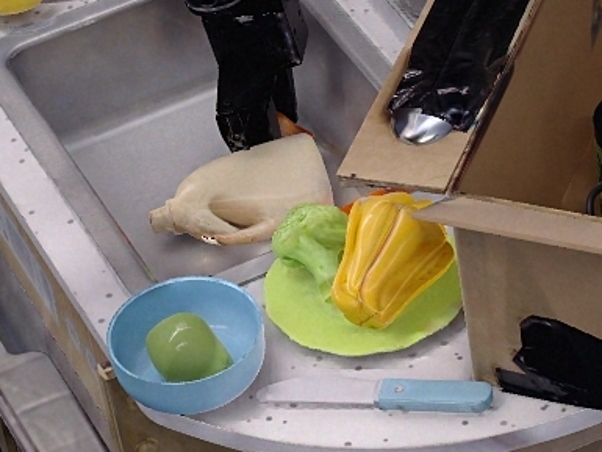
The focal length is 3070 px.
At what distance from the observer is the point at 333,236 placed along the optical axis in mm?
1492

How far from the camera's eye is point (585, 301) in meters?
1.386

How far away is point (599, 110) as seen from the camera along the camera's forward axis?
149.3cm

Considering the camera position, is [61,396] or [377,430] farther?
[61,396]

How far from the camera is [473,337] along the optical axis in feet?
4.691

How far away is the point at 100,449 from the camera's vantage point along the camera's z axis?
5.384ft

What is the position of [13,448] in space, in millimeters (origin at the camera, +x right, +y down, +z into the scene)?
(-183, 141, 1956)

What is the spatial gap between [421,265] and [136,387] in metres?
0.148

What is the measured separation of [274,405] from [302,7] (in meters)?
0.313

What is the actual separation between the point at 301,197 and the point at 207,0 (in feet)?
0.379

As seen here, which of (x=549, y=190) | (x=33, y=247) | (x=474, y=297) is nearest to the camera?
(x=474, y=297)

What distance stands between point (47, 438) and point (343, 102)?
0.795 feet

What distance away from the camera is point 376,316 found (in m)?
1.459

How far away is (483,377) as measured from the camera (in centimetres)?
144.4

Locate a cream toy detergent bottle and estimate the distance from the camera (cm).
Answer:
(227, 202), 162.6 cm

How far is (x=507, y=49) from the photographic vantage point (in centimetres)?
144.8

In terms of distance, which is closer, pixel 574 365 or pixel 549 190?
pixel 574 365

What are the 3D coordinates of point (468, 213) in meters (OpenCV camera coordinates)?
(0.073, -0.005, 1.340)
